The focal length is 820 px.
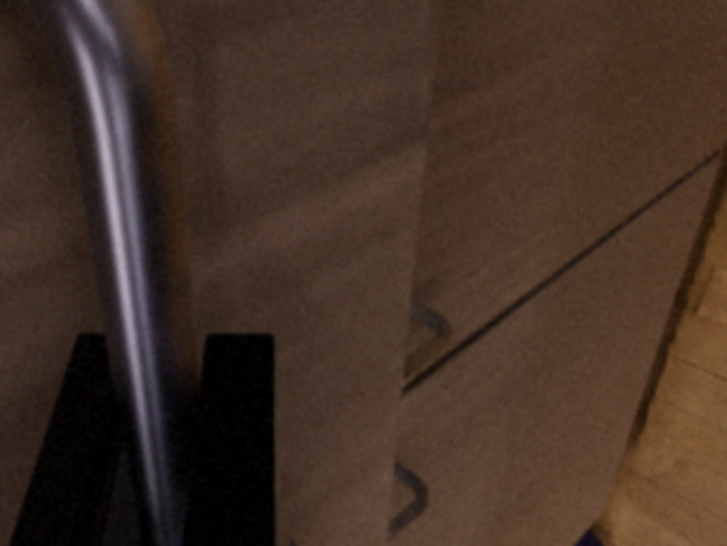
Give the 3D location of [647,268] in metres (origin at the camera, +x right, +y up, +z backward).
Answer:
(0.216, 0.002, -0.656)

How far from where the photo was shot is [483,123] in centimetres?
37.3

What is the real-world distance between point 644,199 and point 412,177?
48.7cm

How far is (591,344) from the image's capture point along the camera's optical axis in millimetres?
627

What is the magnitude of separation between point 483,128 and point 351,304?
25.2cm

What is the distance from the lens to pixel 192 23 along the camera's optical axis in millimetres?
89

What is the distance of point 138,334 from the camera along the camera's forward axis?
0.06m

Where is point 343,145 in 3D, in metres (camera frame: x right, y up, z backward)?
(-0.003, 0.018, -0.119)

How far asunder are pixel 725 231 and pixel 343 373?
29.55 inches

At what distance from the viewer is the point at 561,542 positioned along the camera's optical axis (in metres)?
0.83

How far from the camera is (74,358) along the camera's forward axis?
0.07 meters

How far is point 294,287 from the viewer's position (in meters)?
0.12

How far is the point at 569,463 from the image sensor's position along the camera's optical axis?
0.72 metres

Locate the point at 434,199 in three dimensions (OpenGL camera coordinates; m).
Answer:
(0.030, 0.032, -0.366)

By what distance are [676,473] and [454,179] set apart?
2.341ft

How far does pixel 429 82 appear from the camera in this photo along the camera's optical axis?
0.13 metres
